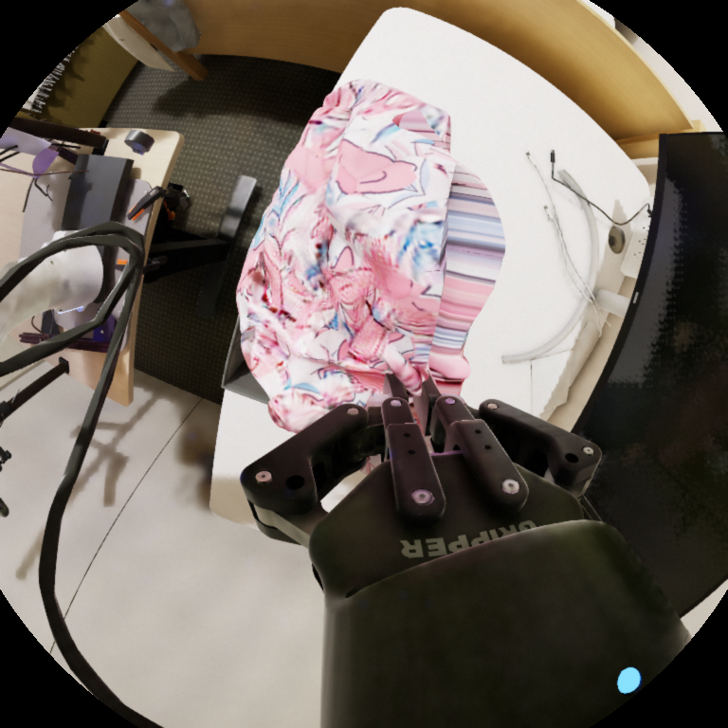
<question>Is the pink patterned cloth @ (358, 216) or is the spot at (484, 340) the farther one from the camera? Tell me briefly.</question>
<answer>It's the spot at (484, 340).</answer>
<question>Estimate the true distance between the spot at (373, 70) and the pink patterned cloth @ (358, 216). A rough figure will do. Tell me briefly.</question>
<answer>That's roughly 0.49 m.</answer>
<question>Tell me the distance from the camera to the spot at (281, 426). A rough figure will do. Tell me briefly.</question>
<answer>I'd say 0.17 m.</answer>
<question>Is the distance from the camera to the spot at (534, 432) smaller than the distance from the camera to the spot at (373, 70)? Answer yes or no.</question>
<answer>yes</answer>
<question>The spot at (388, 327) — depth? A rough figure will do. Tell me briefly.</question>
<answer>I'd say 0.14 m.</answer>
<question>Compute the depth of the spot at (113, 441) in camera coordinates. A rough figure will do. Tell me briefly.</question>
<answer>Its depth is about 0.91 m.</answer>
